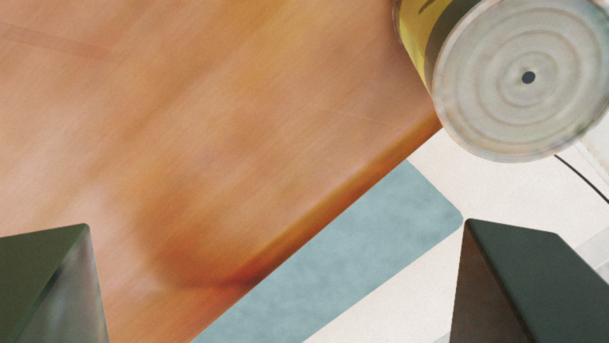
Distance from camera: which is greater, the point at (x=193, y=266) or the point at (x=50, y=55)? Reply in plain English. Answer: The point at (x=193, y=266) lies farther out.
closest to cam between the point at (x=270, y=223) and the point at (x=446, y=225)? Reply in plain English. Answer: The point at (x=270, y=223) is closest.
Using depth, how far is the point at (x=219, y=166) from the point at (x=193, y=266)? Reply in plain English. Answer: About 1.8 inches.
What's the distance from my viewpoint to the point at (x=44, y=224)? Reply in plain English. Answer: The point at (x=44, y=224) sits about 8.8 inches away.
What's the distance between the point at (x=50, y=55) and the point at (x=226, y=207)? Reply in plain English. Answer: Roughly 3.0 inches in a straight line.
